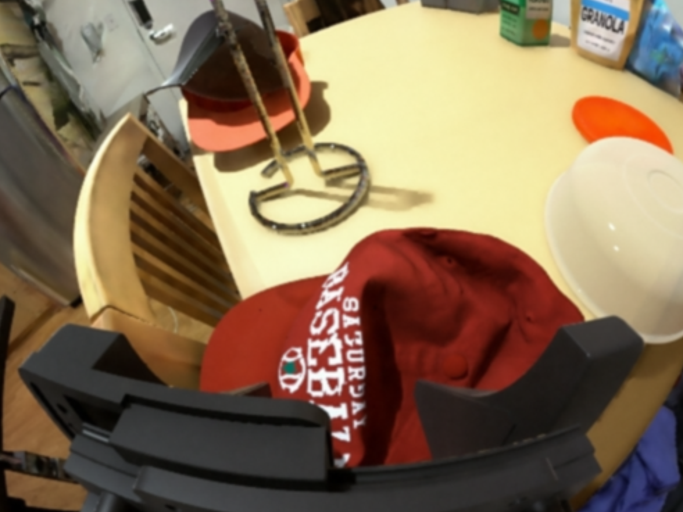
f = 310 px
I wonder if the white dome at (637, 242) is further away from the camera than the green plastic jar at (519, 11).
no
Need to know how much deeper the blue bag at (647, 47) is than pixel (510, 249). Answer in cm.
9.8
Which is closer to where the photo was taken from, the metal stand at (272, 226) or pixel (321, 367)?
pixel (321, 367)
